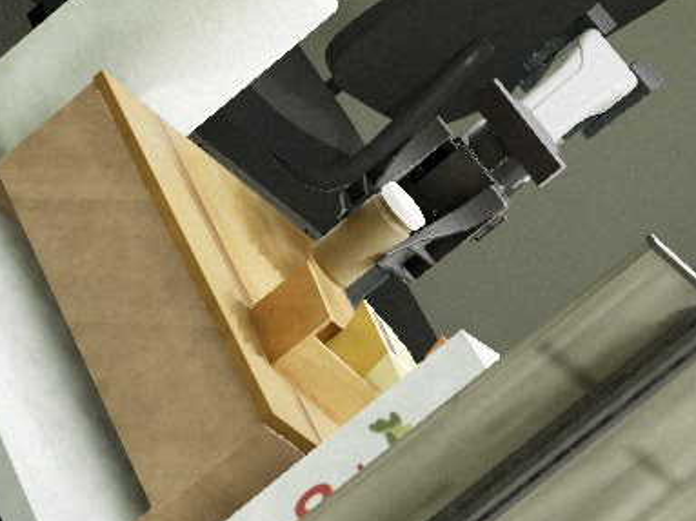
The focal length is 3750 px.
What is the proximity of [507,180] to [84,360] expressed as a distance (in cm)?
45.8

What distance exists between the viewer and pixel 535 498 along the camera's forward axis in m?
2.423

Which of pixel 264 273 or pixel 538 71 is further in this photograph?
pixel 538 71

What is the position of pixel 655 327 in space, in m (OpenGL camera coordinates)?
(0.193, -0.042, -2.353)

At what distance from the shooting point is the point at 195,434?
266.4 centimetres

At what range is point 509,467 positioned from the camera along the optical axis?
2.383 metres

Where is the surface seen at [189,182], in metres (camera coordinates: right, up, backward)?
(-0.121, 0.060, -2.882)

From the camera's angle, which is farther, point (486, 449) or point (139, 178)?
point (139, 178)

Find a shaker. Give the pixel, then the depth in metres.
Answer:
[369, 224], 2.908 metres

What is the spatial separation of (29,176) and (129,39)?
0.146 metres

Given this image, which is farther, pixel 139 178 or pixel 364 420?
pixel 139 178

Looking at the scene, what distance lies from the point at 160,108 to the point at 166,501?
43.2 cm

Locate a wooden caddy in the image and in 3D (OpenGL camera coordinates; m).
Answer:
[308,320], at (-0.029, -0.043, -2.707)

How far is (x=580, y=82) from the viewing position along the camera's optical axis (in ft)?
10.612

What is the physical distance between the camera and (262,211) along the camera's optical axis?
3.018 meters

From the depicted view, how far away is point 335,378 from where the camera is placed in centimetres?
272.5

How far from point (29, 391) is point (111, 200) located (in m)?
0.195

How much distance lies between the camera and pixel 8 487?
255.2cm

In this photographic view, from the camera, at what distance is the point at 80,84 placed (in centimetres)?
296.0
